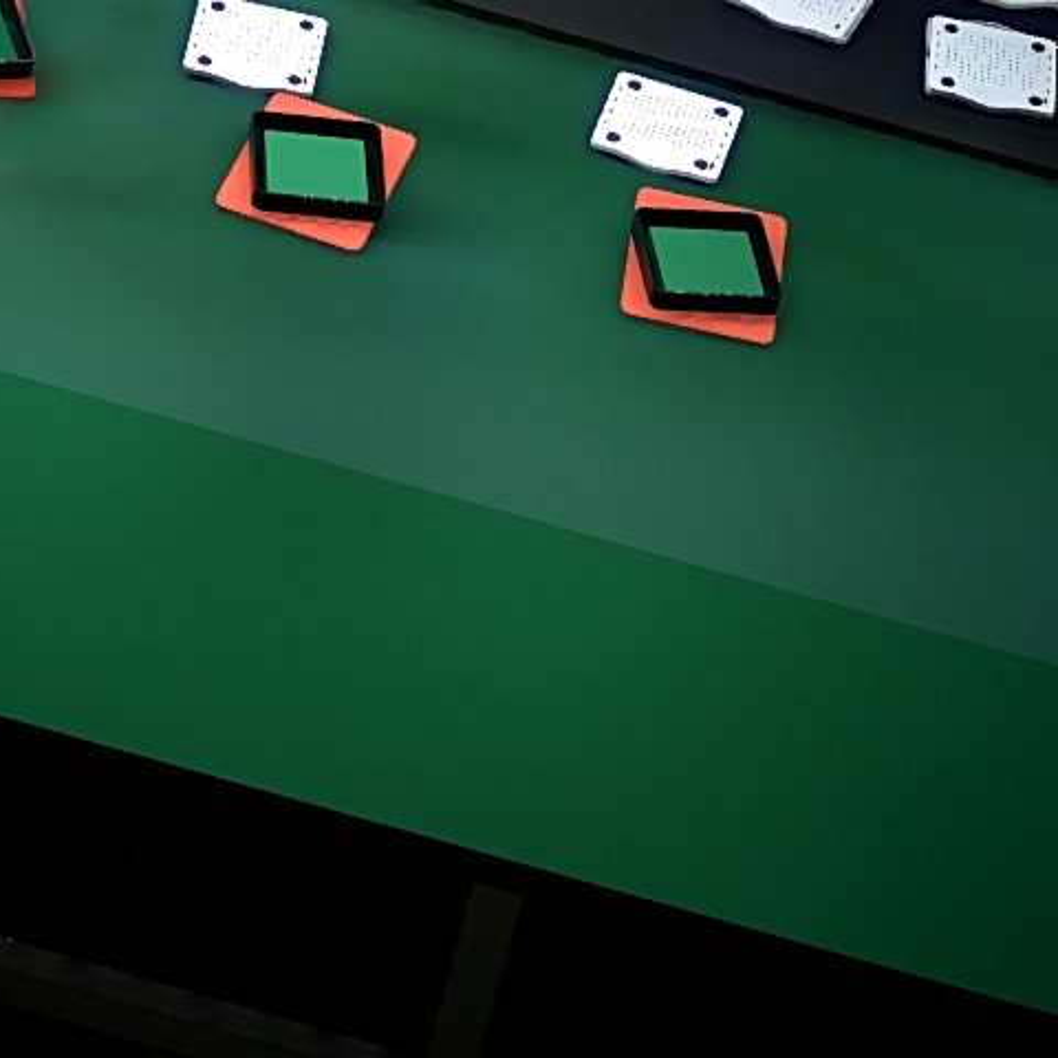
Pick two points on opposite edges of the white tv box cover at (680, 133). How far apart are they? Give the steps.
Actual size: about 10.4 cm
Edge pixels: (604, 110), (729, 149)
Apparent size = sqrt((729 - 604)^2 + (149 - 110)^2) = 131 px
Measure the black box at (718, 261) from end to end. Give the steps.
Actual size: about 11.0 cm
Edge pixels: (637, 257), (775, 264)
Apparent size = sqrt((775 - 637)^2 + (264 - 257)^2) = 138 px
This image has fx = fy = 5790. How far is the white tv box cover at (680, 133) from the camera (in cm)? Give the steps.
Depth = focal length * actual size / apparent size = 5790 * 10.4 / 131 = 459.7 cm
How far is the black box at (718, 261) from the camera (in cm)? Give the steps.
Depth = focal length * actual size / apparent size = 5790 * 11.0 / 138 = 461.5 cm
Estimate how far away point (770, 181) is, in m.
4.597
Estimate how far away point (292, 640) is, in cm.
410.0
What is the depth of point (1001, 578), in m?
4.287
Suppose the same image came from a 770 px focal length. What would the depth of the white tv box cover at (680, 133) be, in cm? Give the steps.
Depth = focal length * actual size / apparent size = 770 * 10.4 / 131 = 61.1 cm
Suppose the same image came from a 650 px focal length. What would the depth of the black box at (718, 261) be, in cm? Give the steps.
Depth = focal length * actual size / apparent size = 650 * 11.0 / 138 = 51.8 cm
